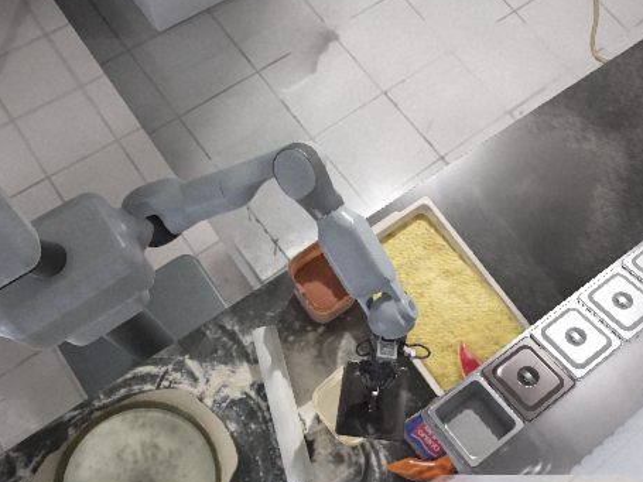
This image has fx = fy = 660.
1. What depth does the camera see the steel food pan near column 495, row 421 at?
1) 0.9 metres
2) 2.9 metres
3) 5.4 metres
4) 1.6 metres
4
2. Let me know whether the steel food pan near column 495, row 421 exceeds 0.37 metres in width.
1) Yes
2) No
2
